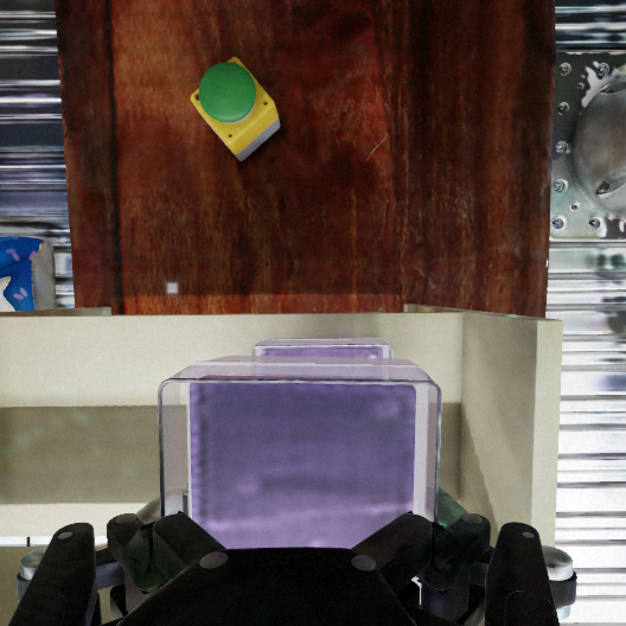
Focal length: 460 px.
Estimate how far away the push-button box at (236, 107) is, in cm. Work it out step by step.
True size ≈ 10.1 cm
Endpoints: (206, 71), (264, 140)
Size in the image = sqrt((264 - 206)^2 + (140 - 71)^2) = 90 px
Distance from the camera = focal length * true size / size in the image = 460 * 10.1 / 90 = 51.6 cm
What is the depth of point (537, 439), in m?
0.215
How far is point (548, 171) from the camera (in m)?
0.560
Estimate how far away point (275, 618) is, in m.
0.081
